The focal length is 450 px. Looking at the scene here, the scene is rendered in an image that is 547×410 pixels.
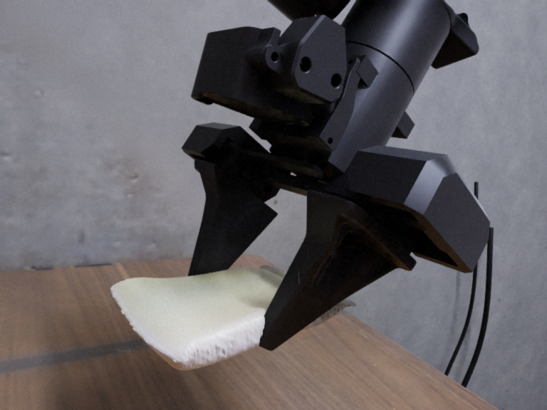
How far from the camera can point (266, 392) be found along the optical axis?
1.182 ft

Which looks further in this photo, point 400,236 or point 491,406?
point 491,406

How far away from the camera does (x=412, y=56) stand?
23.8 cm

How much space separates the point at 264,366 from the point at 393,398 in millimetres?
111

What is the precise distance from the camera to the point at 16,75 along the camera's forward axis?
513 mm

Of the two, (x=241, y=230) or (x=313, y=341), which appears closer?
(x=241, y=230)

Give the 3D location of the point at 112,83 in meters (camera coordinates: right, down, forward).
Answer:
(-0.202, -0.152, 0.567)

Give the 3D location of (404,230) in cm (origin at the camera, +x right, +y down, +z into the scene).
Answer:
(5.7, 1.1, 19.6)

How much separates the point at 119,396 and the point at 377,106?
0.276m

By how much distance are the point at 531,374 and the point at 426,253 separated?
133.5cm

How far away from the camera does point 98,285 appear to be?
53.1 cm

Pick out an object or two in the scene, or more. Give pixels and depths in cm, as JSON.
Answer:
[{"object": "cream sponge", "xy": [176, 332], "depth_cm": 18.9}]

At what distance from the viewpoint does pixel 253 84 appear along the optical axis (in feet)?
0.616

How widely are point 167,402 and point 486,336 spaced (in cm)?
100.5

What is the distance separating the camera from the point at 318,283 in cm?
20.5

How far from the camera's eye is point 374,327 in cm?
90.4

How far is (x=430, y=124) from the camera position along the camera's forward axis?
2.859 feet

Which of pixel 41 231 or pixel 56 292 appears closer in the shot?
pixel 56 292
